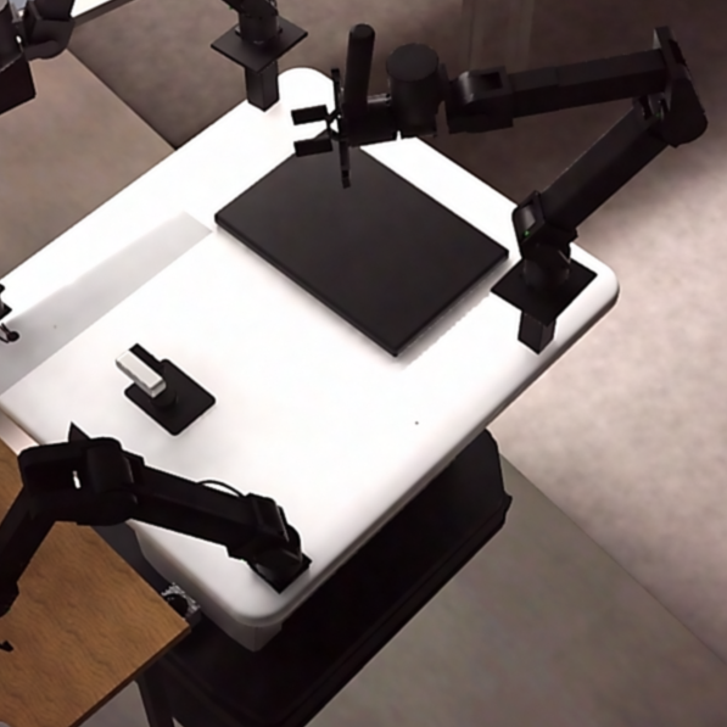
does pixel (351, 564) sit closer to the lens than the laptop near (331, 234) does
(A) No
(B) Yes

(A)

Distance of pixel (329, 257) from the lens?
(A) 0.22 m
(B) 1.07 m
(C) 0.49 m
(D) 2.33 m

(D)

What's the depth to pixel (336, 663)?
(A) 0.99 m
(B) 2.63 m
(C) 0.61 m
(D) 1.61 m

(B)

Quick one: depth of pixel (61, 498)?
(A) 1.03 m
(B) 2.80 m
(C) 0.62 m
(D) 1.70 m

(D)

